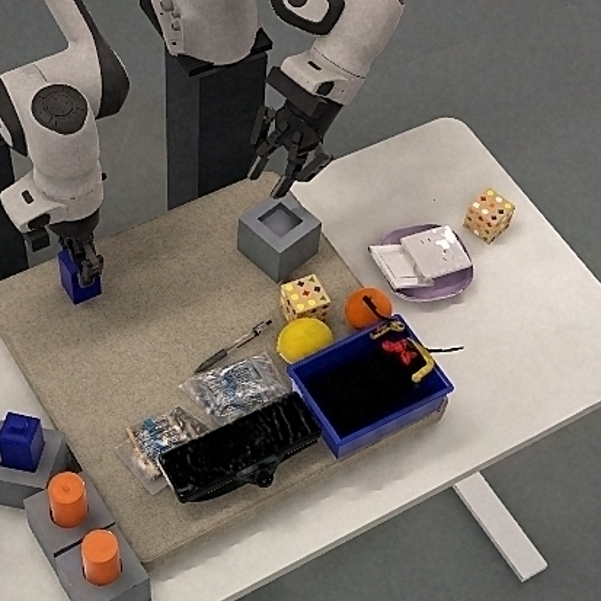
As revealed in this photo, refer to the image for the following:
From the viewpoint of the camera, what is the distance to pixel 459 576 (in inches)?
101.40

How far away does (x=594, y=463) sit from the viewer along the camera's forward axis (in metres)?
2.743

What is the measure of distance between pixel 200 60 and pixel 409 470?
0.906 meters

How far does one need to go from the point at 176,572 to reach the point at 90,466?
18.6cm

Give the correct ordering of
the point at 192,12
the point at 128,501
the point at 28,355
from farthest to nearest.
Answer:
the point at 192,12, the point at 28,355, the point at 128,501

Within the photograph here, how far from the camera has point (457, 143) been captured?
228.6 cm

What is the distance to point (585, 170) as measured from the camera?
321.4cm

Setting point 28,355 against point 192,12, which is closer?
point 28,355

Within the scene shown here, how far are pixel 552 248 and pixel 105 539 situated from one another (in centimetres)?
91.0

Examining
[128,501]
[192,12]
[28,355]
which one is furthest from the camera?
[192,12]

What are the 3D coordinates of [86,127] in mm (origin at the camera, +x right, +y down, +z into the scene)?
(-265, -215, 1671)

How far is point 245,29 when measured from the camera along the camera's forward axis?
239.8cm

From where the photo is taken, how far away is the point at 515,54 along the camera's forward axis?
343.0 cm

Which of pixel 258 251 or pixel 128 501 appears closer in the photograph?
pixel 128 501

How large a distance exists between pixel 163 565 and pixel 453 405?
49.3cm

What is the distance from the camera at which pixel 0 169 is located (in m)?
2.325

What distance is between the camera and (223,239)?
6.768 feet

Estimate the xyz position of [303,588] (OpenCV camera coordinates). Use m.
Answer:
(0.006, 0.551, 2.540)

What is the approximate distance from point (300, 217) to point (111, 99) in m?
0.367

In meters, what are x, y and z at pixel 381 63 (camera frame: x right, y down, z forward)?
(0.206, -0.600, 3.375)

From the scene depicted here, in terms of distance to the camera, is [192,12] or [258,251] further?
[192,12]

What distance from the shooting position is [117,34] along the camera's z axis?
11.037 ft

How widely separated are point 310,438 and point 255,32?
0.933 metres
